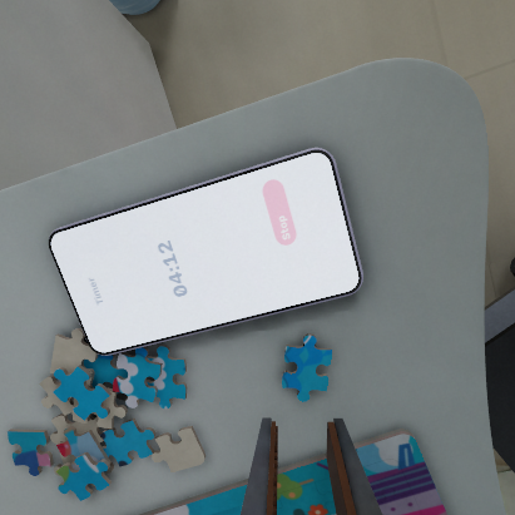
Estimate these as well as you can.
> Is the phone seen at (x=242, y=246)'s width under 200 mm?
Yes.
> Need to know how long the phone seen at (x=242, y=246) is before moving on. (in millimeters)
168
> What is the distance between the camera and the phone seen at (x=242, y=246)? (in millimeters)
166
